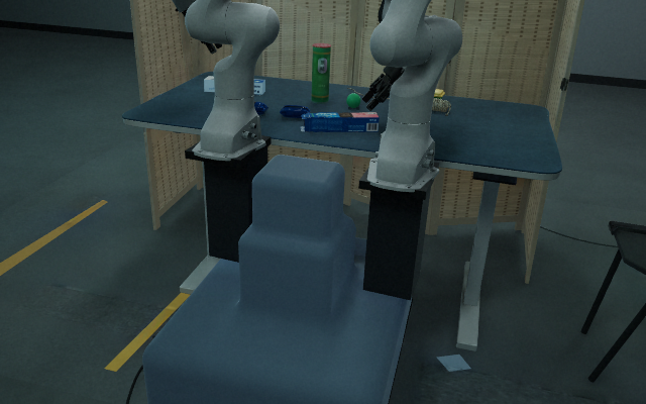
Question: I need to know: is the cookie box @ (313, 122) nearer the camera than the spot at pixel (285, 76) is? Return a boolean.
Answer: True

Question: Length of the straight line joining the black stool @ (633, 241) and the green chips can @ (317, 63)?
Answer: 1.21m.

Question: Please give distance of the sheet @ (459, 364) from the blue packet @ (288, 111).
Answer: 1.02m.

